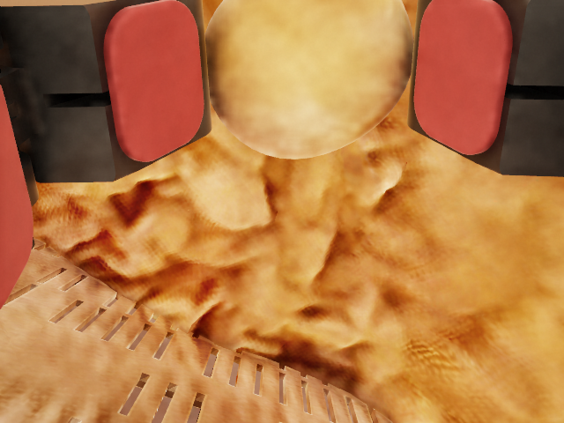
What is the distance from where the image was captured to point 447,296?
0.746ft

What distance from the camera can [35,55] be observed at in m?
0.115

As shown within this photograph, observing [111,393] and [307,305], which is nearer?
[111,393]

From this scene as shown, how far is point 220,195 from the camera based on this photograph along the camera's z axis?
246mm

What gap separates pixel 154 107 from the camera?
130 mm

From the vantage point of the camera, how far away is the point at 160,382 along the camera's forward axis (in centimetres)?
19.6

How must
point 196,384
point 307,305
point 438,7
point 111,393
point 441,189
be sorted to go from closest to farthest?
point 438,7, point 111,393, point 196,384, point 441,189, point 307,305

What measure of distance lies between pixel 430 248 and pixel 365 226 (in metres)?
0.029

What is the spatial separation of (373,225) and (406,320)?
0.043 metres

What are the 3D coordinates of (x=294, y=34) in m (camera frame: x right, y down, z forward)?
(0.003, -0.043, 0.139)

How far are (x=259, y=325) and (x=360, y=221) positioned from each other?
6.3cm

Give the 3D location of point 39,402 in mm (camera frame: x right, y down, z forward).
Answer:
(-68, 54, 160)

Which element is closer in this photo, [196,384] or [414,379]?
[196,384]

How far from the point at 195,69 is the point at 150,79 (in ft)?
0.055

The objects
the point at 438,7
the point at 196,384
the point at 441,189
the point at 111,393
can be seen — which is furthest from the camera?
the point at 441,189

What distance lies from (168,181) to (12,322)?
0.299ft

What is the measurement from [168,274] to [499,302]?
14.4cm

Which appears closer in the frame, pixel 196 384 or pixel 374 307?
pixel 196 384

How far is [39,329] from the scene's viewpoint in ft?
0.666

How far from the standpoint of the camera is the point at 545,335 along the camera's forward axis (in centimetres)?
20.4

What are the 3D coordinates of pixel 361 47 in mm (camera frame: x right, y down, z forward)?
(20, -41, 141)

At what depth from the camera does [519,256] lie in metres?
0.213

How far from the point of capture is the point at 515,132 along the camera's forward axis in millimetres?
123
